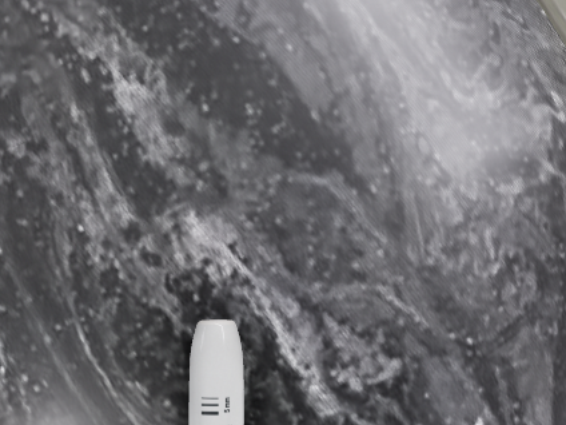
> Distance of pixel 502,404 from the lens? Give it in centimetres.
21.2 cm
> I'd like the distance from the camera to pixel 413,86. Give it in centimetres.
22.5 cm
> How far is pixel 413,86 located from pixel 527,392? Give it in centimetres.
14.1 cm
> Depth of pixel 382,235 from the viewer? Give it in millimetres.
213 mm
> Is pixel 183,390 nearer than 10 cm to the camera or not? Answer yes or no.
no
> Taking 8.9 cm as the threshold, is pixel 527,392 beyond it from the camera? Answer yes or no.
yes
